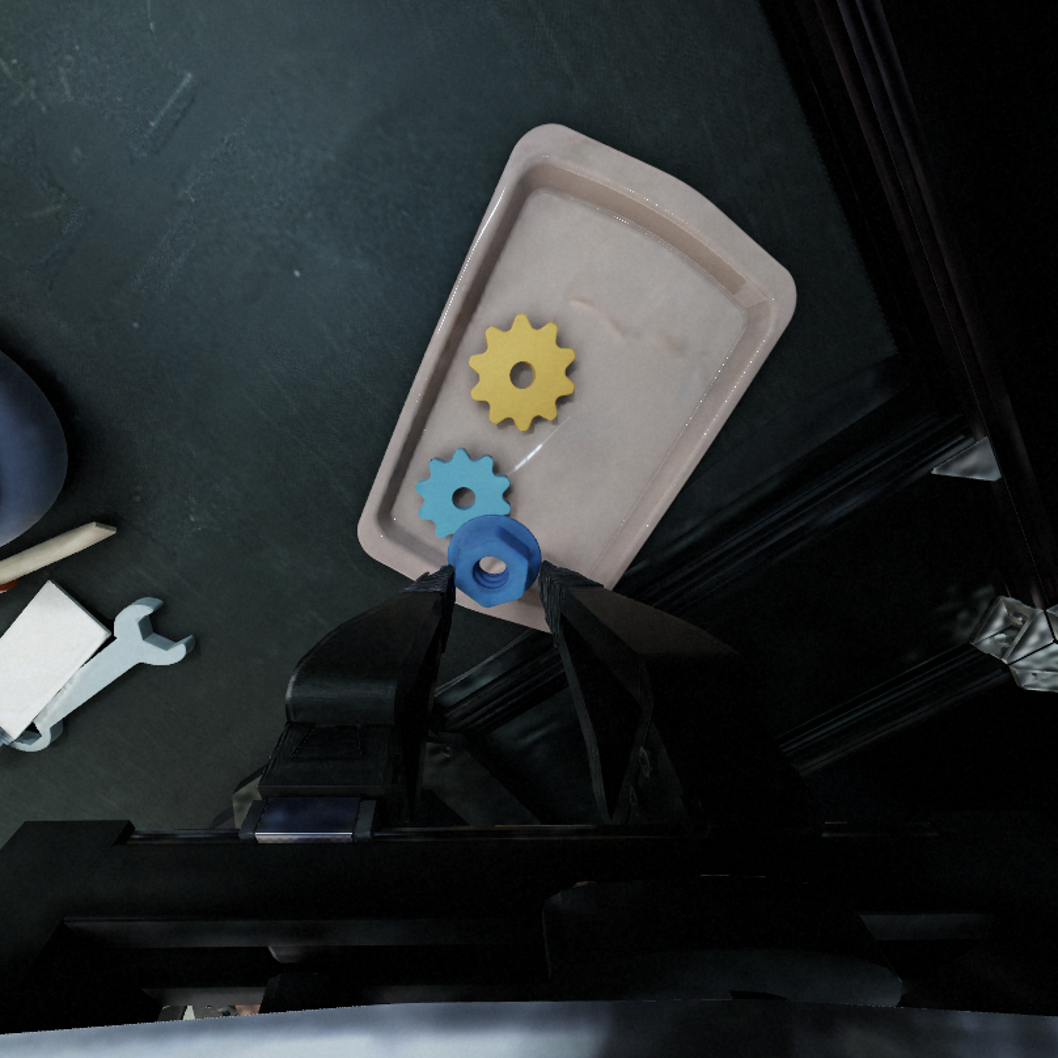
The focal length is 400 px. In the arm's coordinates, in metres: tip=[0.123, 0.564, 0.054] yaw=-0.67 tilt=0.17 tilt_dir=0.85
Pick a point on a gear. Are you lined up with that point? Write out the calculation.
Gear: pixel (453, 477)
Where the gripper would land: (488, 511)
Offset right in the image ≈ -0.018 m
Offset up in the image ≈ 0.019 m
Image right, in the arm's axes = (cos(yaw), sin(yaw)) = (cos(-0.67), sin(-0.67)) = (0.784, -0.621)
Image up, in the arm's axes = (-sin(yaw), cos(yaw)) = (0.621, 0.784)
Move = offset right * image right + offset up * image up = -0.018 * (0.784, -0.621) + 0.019 * (0.621, 0.784) = (-0.002, 0.026) m
Target = tip + move = (0.123, 0.564) + (-0.002, 0.026) = (0.121, 0.590) m
Length of the move = sqrt((-0.002)^2 + 0.026^2) = 0.026 m
Lined up (within 0.02 m)? 0.026 >= 0.02, so no
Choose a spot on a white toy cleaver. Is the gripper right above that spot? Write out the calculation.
White toy cleaver: pixel (20, 685)
Where the gripper would land: (488, 511)
Offset right in the image ≈ -0.295 m
Offset up in the image ≈ -0.116 m
Image right, in the arm's axes = (cos(yaw), sin(yaw)) = (cos(-0.67), sin(-0.67)) = (0.784, -0.621)
Image up, in the arm's axes = (-sin(yaw), cos(yaw)) = (0.621, 0.784)
Move = offset right * image right + offset up * image up = -0.295 * (0.784, -0.621) + (-0.116) * (0.621, 0.784) = (-0.303, 0.092) m
Target = tip + move = (0.123, 0.564) + (-0.303, 0.092) = (-0.180, 0.656) m
Length of the move = sqrt((-0.303)^2 + 0.092^2) = 0.317 m
Lined up (within 0.02 m)? 0.317 >= 0.02, so no
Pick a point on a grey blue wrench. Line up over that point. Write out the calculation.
Grey blue wrench: pixel (83, 686)
Where the gripper would land: (488, 511)
Offset right in the image ≈ -0.258 m
Offset up in the image ≈ -0.119 m
Image right, in the arm's axes = (cos(yaw), sin(yaw)) = (cos(-0.67), sin(-0.67)) = (0.784, -0.621)
Image up, in the arm's axes = (-sin(yaw), cos(yaw)) = (0.621, 0.784)
Move = offset right * image right + offset up * image up = -0.258 * (0.784, -0.621) + (-0.119) * (0.621, 0.784) = (-0.276, 0.067) m
Target = tip + move = (0.123, 0.564) + (-0.276, 0.067) = (-0.153, 0.631) m
Length of the move = sqrt((-0.276)^2 + 0.067^2) = 0.284 m
Lined up before moving (within 0.02 m)? 0.284 >= 0.02, so no
